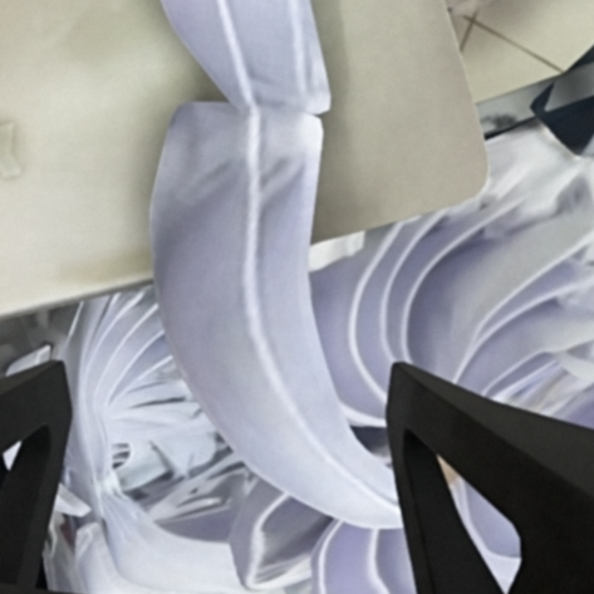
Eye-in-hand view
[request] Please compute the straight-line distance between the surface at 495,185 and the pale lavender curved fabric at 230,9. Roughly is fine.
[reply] 15 centimeters
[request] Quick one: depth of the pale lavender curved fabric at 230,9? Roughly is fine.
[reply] 13 centimeters
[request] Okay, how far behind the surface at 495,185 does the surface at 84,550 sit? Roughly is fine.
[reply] 13 centimeters
